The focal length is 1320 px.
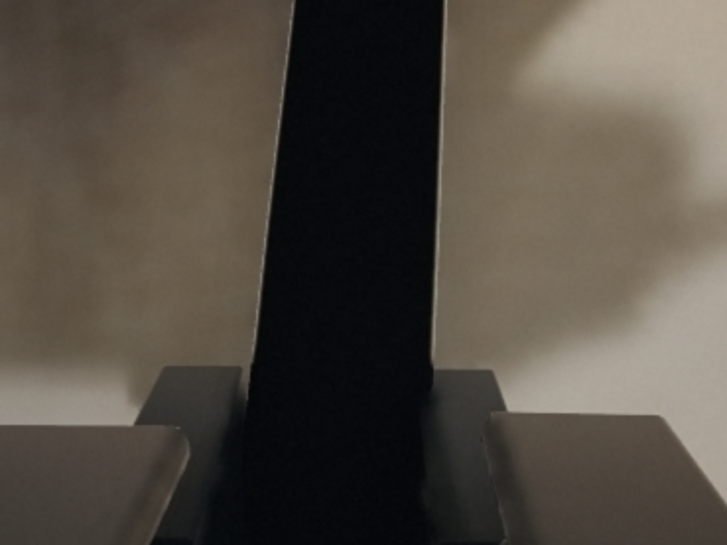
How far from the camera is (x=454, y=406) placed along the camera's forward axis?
0.317 feet

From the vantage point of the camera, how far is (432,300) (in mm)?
96

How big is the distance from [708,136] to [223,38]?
2.10 inches

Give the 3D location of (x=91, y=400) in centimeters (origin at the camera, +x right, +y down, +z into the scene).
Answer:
(-3.4, 1.6, 16.2)

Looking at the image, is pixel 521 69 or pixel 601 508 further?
pixel 521 69

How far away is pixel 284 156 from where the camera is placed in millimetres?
91

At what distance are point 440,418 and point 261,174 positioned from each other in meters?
0.059

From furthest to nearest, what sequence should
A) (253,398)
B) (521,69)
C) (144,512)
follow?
(521,69) > (253,398) > (144,512)

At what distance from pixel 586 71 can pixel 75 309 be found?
0.212 feet

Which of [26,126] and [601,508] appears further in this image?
[26,126]

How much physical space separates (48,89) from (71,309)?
2.8 centimetres

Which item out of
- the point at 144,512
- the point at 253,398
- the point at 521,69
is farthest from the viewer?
the point at 521,69

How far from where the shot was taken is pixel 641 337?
0.158m

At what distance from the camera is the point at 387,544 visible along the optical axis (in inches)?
4.22

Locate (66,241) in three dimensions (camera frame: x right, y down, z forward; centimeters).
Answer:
(-3.4, -0.4, 15.0)

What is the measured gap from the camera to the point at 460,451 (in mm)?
87

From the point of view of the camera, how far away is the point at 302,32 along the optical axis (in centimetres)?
8.6

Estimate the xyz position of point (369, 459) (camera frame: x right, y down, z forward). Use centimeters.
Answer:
(0.0, 1.5, 10.3)

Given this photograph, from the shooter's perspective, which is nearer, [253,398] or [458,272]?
[253,398]

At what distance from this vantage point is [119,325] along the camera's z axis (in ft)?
0.512

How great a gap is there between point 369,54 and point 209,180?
0.204 ft

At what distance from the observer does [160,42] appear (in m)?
0.137

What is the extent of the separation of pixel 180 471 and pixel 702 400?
116 mm
